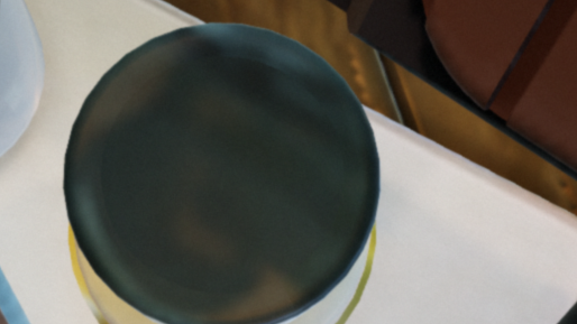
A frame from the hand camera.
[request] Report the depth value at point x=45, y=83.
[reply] 18.9 centimeters
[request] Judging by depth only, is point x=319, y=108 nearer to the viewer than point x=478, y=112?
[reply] no
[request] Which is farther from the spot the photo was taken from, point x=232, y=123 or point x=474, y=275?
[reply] point x=474, y=275
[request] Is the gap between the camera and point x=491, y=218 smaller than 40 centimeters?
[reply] yes
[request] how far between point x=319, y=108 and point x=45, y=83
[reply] 10.2 centimeters
